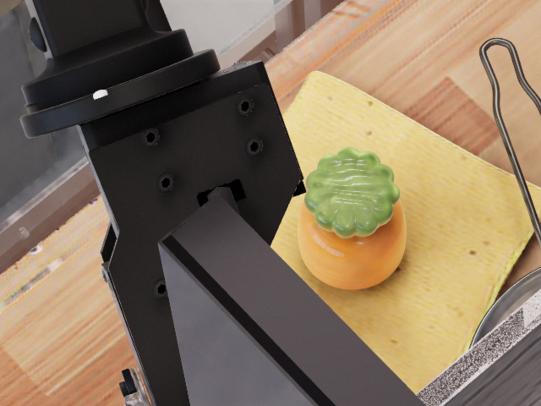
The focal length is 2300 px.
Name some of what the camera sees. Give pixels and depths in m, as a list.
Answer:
- silver metal pan (527,283): 0.773 m

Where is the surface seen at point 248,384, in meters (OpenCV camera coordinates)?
(-0.003, 0.029, 0.364)

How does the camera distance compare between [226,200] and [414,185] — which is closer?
[226,200]

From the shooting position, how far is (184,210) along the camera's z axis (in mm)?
546

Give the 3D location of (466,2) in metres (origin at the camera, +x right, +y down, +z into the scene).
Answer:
(0.073, -0.075, 0.857)

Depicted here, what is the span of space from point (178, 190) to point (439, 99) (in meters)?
0.307

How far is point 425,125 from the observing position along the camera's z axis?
0.834 metres

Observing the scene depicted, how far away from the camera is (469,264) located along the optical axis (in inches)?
31.64

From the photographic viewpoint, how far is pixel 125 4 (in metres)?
0.546

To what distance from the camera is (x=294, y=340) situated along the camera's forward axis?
34.3cm

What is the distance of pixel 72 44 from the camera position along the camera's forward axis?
54.5 centimetres

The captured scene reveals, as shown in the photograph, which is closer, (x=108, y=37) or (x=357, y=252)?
(x=108, y=37)

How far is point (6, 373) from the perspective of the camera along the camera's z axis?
798mm

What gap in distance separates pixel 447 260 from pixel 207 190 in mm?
270

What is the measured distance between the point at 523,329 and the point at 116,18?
21.5cm

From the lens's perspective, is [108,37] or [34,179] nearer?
[108,37]

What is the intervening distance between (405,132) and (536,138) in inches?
1.88

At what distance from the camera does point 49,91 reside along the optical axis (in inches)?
21.37
